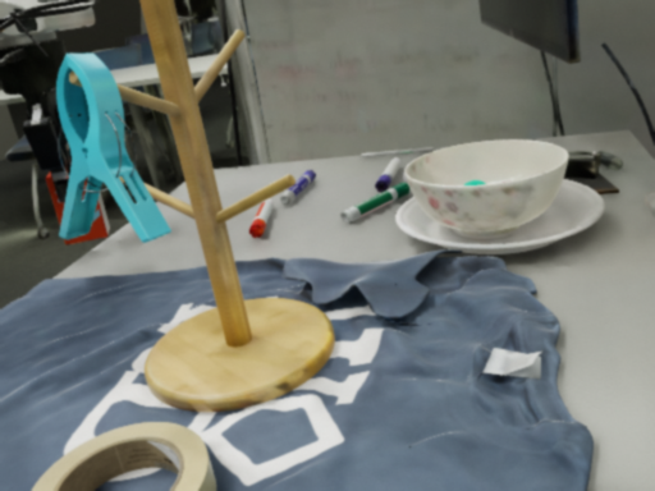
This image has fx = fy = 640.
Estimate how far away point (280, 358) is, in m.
0.514
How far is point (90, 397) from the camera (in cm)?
53.0
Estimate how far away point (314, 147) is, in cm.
174.0
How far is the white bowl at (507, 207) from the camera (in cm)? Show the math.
Real span ~ 15.4 cm
Edge pixels: (414, 197), (562, 179)
Apparent span = sqrt((562 - 414)**2 + (197 - 179)**2) = 149 px
Distance from the camera = focal length * real span / apparent span = 640 * 15.4 / 149 = 66.1 cm
